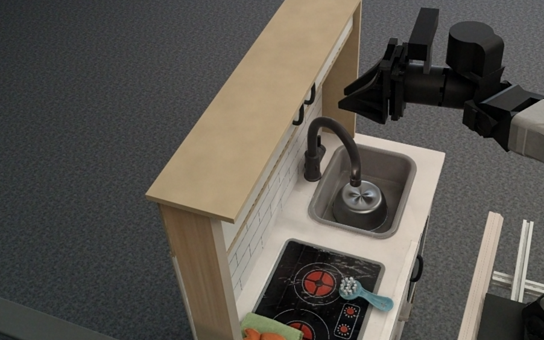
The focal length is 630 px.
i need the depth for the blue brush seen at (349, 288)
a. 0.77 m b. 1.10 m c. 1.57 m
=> b.
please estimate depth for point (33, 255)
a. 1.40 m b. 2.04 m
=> b.
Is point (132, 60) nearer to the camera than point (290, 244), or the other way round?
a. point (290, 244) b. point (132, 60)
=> a.
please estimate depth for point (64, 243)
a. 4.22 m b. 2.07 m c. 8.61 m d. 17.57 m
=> b.
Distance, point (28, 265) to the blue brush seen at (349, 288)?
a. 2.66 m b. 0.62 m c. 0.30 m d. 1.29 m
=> d.
